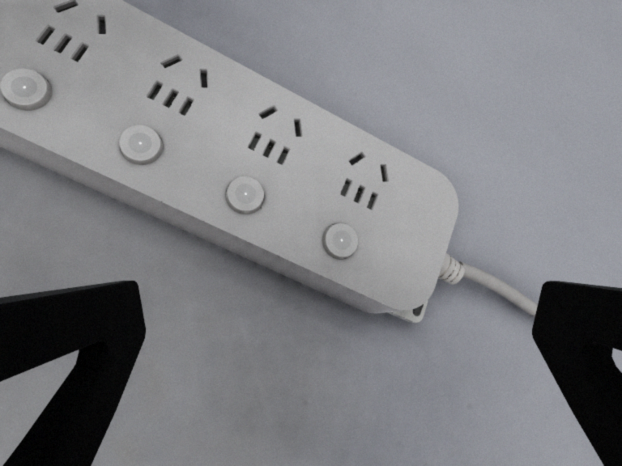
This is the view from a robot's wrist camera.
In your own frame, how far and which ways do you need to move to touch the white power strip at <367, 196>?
18 mm to the right, then 7 mm up, then 79 mm forward
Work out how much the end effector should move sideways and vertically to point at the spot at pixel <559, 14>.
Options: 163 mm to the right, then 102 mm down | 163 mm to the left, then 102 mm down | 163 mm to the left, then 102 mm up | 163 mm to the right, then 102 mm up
163 mm to the right, then 102 mm up
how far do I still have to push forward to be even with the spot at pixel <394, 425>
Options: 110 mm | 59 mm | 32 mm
59 mm
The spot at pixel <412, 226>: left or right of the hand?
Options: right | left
right
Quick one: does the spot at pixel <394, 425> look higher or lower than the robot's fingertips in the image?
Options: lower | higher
lower
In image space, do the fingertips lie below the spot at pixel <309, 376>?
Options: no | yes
no
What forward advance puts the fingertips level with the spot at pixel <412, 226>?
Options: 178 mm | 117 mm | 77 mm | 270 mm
77 mm
